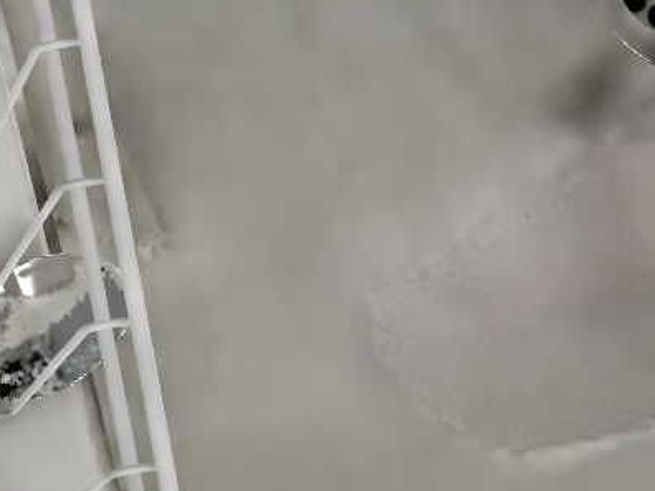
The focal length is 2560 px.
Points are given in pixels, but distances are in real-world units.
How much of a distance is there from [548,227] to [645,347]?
6.9 cm

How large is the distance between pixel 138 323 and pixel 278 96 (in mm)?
383

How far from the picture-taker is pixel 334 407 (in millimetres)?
1110

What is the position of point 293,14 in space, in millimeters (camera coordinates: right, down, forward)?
(-15, -104, 1143)

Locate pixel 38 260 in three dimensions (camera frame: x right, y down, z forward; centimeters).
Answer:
(-10.5, 0.5, 92.5)

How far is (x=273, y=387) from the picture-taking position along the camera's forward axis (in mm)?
1105

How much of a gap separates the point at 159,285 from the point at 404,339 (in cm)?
11.1

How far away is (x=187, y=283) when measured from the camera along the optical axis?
1.104 m

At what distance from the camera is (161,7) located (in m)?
1.128

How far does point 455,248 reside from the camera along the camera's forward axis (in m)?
1.140

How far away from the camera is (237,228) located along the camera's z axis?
3.659 feet

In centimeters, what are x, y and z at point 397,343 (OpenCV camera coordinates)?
(3.1, 4.3, 112.3)

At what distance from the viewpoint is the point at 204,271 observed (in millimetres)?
1107

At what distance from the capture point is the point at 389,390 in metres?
1.118

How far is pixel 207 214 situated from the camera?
111.3 cm
